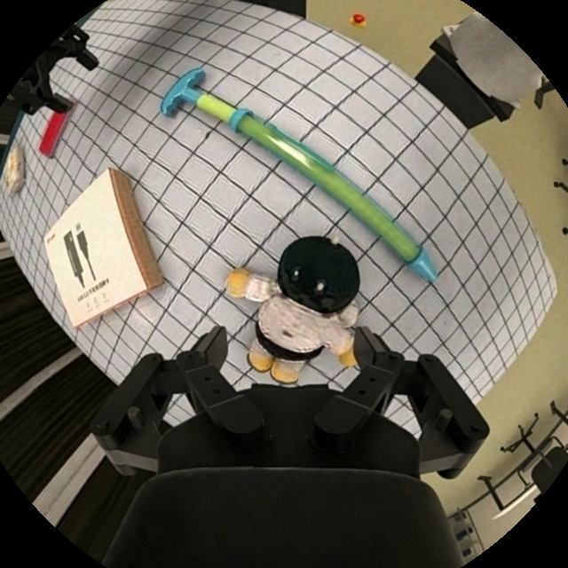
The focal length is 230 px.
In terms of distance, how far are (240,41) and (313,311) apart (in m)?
0.384

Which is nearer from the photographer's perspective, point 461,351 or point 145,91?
point 145,91

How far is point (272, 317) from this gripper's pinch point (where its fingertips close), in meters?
0.081

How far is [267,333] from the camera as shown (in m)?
0.241

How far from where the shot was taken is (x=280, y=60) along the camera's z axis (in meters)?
0.201

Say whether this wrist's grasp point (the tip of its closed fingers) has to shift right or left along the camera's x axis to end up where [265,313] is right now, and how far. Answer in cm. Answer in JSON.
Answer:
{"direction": "left", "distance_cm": 2.3}

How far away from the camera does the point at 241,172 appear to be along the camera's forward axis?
0.244 m

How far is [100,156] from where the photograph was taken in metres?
0.240

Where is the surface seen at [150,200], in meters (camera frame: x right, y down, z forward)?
(-0.176, -0.111, 0.255)

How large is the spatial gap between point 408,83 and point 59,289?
0.615 m

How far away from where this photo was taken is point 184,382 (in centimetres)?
9.9

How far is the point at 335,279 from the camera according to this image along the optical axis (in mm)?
200

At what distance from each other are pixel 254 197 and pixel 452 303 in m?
0.301

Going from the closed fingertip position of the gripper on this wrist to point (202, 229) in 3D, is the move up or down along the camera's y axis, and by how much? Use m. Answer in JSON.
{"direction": "up", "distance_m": 0.102}

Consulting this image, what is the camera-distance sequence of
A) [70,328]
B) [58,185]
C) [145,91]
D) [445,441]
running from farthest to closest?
[70,328]
[58,185]
[145,91]
[445,441]

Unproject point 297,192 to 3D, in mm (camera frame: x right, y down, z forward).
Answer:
(16, -104, 246)

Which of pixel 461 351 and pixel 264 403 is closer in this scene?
pixel 264 403

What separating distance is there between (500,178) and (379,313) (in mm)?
295

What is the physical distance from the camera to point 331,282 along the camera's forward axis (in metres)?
0.200

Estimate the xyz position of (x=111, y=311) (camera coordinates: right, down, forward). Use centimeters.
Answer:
(-28.1, 4.5, 30.0)

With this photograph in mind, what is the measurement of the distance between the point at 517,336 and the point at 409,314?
0.963ft

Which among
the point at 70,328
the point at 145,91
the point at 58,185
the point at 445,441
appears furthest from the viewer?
the point at 70,328

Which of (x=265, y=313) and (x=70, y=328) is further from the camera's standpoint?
(x=70, y=328)

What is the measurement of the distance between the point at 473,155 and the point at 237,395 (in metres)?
0.388

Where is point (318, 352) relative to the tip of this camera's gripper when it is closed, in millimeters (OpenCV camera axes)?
(36, 45, 108)

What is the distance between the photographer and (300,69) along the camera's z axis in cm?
20.4

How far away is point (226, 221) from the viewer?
0.848 ft
